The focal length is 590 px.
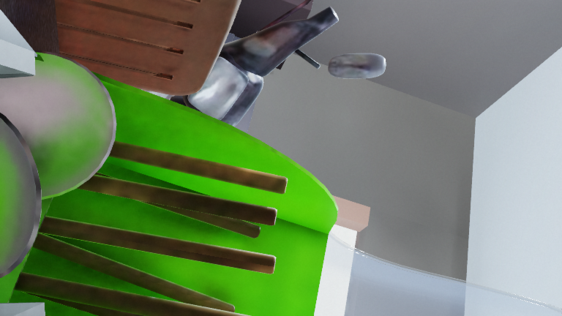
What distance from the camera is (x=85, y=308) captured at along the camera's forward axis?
0.244 m

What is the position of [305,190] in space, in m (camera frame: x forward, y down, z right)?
(0.274, 0.015, 0.011)

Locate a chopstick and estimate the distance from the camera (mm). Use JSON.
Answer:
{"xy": [149, 156], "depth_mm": 233}

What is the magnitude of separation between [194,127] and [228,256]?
0.185 ft

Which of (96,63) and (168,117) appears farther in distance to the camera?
(96,63)

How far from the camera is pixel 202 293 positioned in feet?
0.889

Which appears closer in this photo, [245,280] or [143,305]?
[143,305]

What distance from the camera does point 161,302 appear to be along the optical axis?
20.8 centimetres

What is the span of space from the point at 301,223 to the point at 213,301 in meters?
0.064

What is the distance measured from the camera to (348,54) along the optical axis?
128.3 centimetres

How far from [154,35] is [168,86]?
0.092 metres

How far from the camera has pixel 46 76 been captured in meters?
0.202

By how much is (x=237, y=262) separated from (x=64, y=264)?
0.096 metres

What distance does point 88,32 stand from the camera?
84.7cm

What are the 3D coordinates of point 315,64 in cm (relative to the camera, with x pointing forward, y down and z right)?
(129.7, -20.6, 7.5)

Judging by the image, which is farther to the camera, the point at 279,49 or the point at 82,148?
the point at 279,49

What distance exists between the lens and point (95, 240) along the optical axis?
21.8 centimetres

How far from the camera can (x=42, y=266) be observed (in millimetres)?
261
